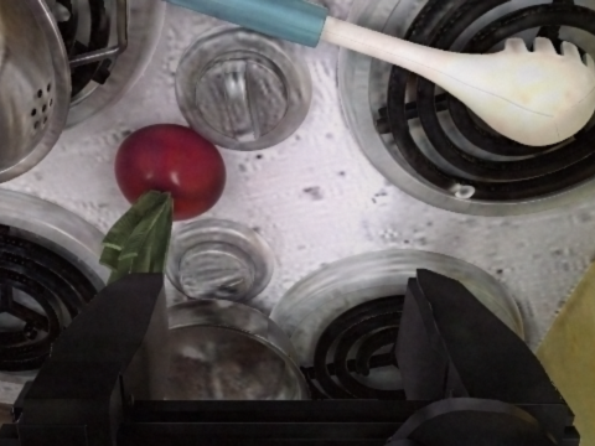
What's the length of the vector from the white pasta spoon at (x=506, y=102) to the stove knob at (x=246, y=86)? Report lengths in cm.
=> Approx. 9.1 cm
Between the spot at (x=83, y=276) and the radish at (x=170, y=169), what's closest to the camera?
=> The radish at (x=170, y=169)
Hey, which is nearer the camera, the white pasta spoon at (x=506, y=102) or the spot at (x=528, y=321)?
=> The white pasta spoon at (x=506, y=102)
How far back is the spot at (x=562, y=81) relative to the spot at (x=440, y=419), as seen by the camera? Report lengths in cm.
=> Approx. 12.0 cm
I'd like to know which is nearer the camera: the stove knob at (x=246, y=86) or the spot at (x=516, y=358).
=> The spot at (x=516, y=358)
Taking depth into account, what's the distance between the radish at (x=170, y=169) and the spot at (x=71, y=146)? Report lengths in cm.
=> Approx. 5.0 cm
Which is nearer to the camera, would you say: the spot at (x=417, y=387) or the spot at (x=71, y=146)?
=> The spot at (x=417, y=387)
